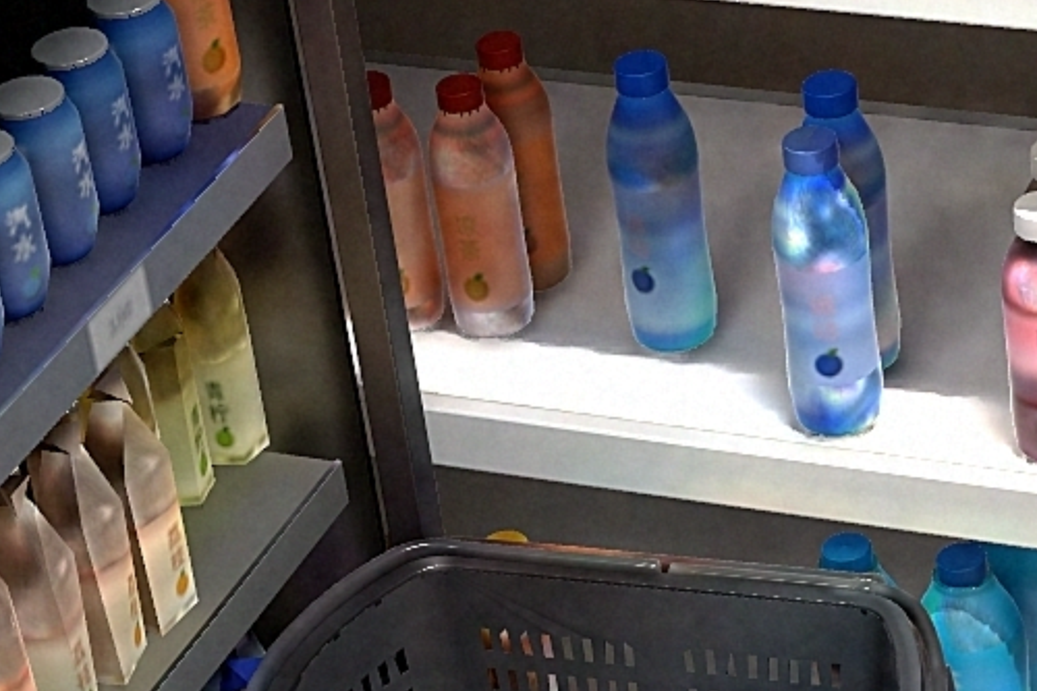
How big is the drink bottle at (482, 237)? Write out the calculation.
Physical size ≈ 21.0 cm
Opposite edges: (456, 74), (499, 336)
Size in the image = √((499 − 456)² + (336 − 74)²) = 266 px
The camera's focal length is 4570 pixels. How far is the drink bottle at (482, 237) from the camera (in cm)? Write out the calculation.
Depth = focal length × physical size ÷ size in the image = 4570 × 21.0 ÷ 266 = 360.8 cm
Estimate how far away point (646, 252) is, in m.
3.382
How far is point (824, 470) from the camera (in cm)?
330.1
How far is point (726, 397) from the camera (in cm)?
338.0
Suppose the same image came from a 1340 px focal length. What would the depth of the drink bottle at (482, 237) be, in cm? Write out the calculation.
Depth = focal length × physical size ÷ size in the image = 1340 × 21.0 ÷ 266 = 105.8 cm
